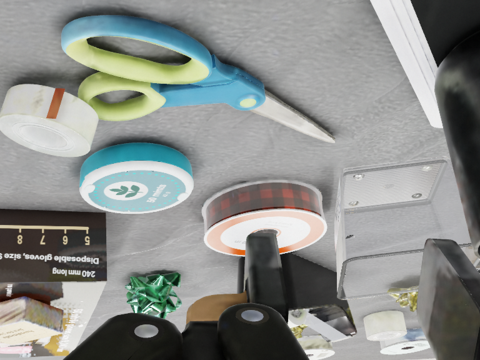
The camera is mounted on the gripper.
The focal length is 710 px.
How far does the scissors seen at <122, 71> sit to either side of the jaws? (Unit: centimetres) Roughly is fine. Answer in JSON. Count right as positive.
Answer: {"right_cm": -8}
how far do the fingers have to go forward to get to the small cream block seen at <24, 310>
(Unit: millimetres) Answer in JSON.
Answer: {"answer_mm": 317}
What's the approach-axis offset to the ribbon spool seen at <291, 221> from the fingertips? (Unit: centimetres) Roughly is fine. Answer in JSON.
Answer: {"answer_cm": 36}
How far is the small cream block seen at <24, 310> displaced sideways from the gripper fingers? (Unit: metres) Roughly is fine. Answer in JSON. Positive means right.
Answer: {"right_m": -0.18}
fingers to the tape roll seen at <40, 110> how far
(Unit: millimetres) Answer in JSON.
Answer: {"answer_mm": 249}
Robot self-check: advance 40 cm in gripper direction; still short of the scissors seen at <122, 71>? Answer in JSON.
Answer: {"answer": false}
